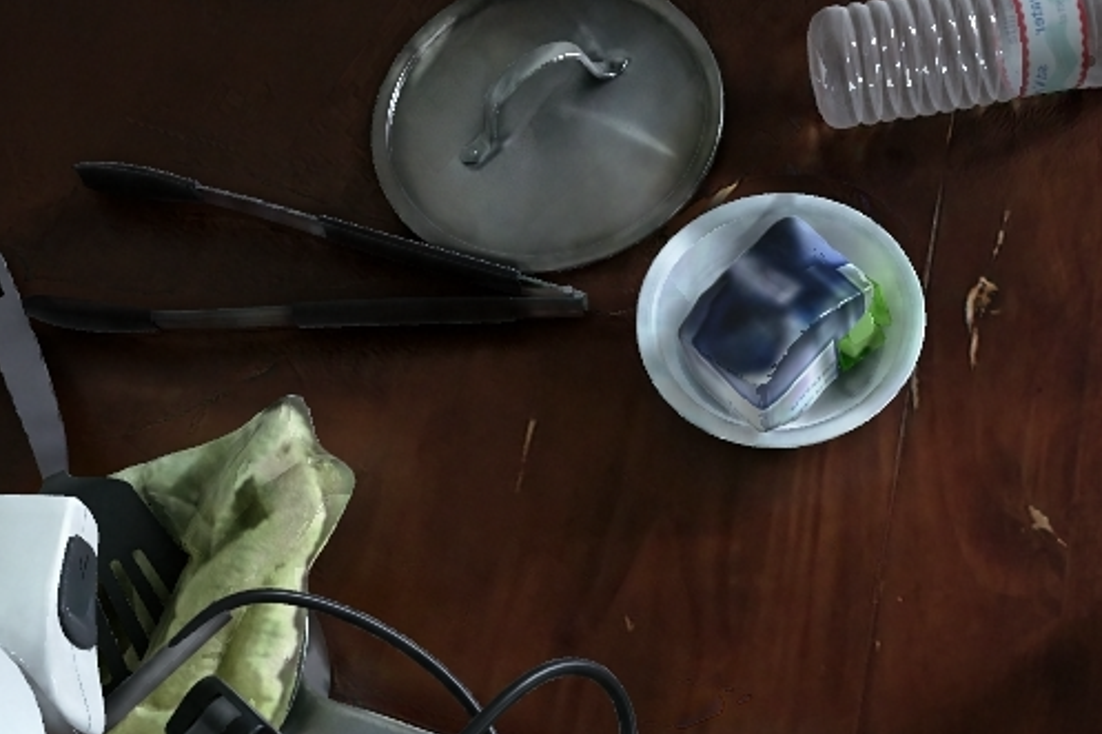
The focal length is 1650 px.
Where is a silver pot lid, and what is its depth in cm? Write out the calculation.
Location: (531, 138)
Edges: (372, 121), (722, 121)
Span in pixels = 722 − 372 = 350 px
Actual span ≈ 19.3 cm
Distance from the camera = focal length × actual span / span in pixels = 1650 × 19.3 / 350 = 91.0 cm
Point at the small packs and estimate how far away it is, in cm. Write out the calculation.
Location: (792, 289)
Edges: (714, 398), (840, 253)
Span in pixels = √((840 − 714)² + (398 − 253)²) = 192 px
Actual span ≈ 9.0 cm
Distance from the camera = focal length × actual span / span in pixels = 1650 × 9.0 / 192 = 77.3 cm
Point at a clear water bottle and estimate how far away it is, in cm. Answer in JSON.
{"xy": [976, 56], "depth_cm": 81.3}
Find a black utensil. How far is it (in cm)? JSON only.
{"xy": [313, 315], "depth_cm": 84.2}
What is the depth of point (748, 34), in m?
0.905
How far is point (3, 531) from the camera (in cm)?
43.9
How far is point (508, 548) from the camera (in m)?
0.792
